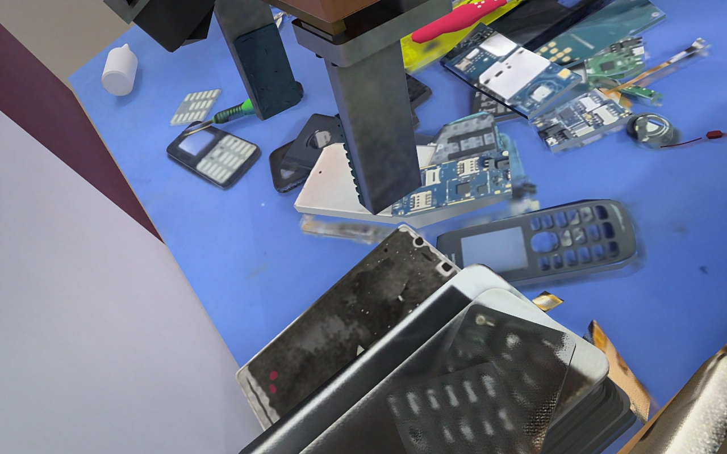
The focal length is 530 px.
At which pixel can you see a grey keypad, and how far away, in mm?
(195, 106), 544 mm

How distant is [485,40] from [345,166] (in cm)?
14.8

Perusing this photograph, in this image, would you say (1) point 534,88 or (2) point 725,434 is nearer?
(2) point 725,434

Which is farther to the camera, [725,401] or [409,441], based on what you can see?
[409,441]

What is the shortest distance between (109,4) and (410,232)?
183 mm

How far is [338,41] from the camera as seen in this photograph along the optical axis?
0.434 ft

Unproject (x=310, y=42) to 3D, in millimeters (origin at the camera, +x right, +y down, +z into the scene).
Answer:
(-14, -50, 142)

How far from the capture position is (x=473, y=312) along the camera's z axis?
199 millimetres

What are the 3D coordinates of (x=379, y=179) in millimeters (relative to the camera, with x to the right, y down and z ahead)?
(6, -17, 189)

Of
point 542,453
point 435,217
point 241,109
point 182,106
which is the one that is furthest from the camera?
point 182,106

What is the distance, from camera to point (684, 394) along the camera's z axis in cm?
13.2

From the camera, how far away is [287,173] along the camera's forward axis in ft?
1.360

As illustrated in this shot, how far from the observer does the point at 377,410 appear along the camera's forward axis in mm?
194

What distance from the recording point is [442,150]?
344mm

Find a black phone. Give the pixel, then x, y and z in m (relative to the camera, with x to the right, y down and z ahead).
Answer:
(207, 145), at (-0.144, -0.075, 0.486)

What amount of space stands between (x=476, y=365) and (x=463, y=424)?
0.020 meters

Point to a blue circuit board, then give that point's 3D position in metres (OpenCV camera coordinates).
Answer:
[485, 169], at (0.073, -0.035, 0.316)

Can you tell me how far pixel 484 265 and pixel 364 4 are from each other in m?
0.124

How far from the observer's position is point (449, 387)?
183mm

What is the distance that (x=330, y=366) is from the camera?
267 millimetres

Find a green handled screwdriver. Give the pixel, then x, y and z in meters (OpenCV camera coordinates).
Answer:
(222,118), at (-0.131, -0.101, 0.491)
